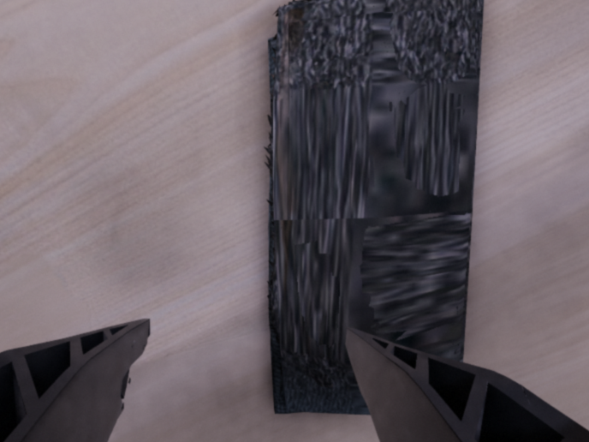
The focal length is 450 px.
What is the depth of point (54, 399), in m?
0.065
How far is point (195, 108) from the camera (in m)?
0.160
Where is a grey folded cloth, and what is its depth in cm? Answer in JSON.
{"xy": [403, 167], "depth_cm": 15.4}
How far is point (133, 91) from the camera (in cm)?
15.9
